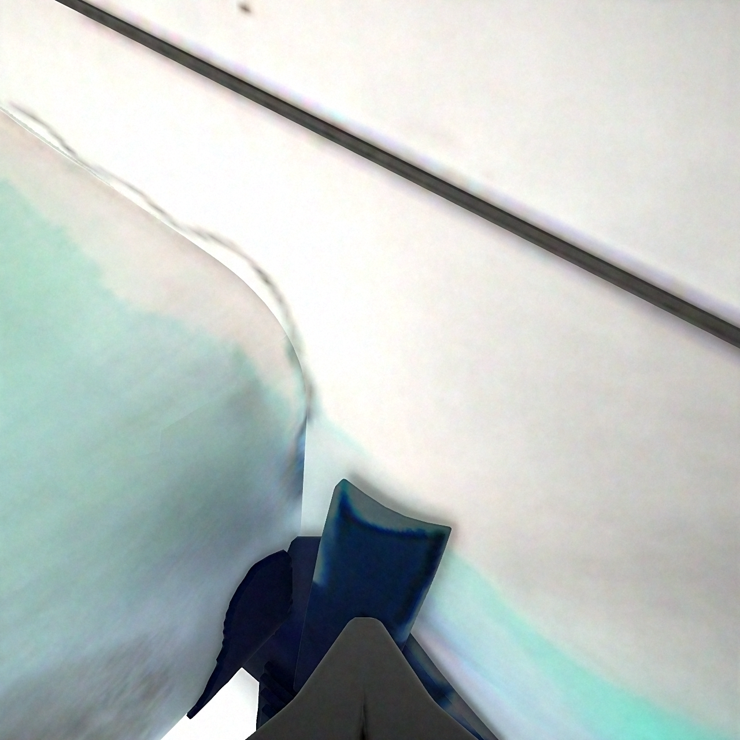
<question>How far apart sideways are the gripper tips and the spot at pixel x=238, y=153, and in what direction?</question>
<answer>1.9cm to the left, roughly.</answer>
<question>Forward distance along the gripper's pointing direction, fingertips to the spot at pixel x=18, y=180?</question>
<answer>Around 4.6cm forward.</answer>
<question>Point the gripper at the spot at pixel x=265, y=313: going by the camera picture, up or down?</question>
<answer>It's up.</answer>
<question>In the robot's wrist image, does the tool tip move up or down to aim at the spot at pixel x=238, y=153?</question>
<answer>I'd say up.</answer>
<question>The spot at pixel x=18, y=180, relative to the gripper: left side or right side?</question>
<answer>Pretty sure it's left.</answer>
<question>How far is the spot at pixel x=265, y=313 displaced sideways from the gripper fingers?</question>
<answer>Should be 1.7cm to the left.</answer>
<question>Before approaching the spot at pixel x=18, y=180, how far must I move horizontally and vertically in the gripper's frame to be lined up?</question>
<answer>Move 6.2cm to the left and 6.6cm up.</answer>
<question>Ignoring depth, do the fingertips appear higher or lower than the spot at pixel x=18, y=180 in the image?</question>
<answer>The fingertips are lower in the image.</answer>
